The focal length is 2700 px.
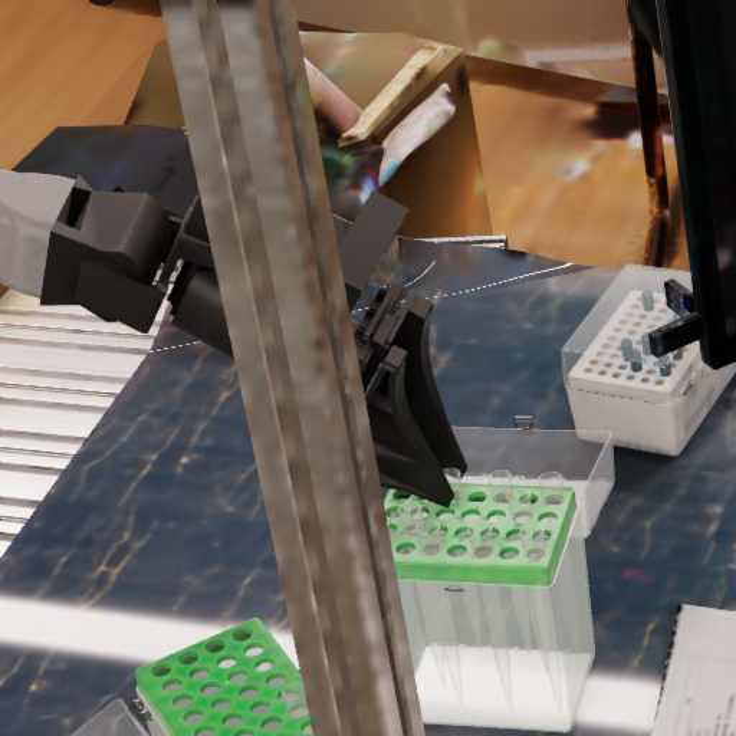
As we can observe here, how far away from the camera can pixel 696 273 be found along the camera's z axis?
1.68m

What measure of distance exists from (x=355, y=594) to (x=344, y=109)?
2.35m

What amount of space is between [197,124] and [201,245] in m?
0.82

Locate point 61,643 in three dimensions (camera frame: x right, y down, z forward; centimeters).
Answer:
(-21.3, 19.1, 187.0)

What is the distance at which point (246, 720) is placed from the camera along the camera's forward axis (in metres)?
1.56

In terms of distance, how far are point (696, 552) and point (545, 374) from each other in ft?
0.83

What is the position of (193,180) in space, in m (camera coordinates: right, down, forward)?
(-0.193, -0.208, 2.987)

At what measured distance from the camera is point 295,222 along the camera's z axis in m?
0.82

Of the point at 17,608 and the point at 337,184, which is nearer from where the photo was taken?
the point at 17,608

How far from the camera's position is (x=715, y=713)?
66.71 inches

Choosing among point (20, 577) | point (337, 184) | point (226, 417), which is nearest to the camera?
point (20, 577)

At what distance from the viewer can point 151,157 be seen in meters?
3.04

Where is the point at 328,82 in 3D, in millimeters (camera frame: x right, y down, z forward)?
(-47, -336, 3176)

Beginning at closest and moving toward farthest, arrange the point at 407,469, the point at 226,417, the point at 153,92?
1. the point at 407,469
2. the point at 226,417
3. the point at 153,92

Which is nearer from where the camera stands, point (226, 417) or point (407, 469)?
point (407, 469)

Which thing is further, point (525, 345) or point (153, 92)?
point (153, 92)

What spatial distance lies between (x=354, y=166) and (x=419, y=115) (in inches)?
5.97

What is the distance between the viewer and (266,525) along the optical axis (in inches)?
76.51

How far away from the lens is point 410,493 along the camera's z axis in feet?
5.53

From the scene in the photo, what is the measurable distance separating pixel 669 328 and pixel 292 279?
882 millimetres

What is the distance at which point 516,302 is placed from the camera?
213.1cm

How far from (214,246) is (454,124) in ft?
8.68

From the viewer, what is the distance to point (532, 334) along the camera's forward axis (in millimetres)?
2091
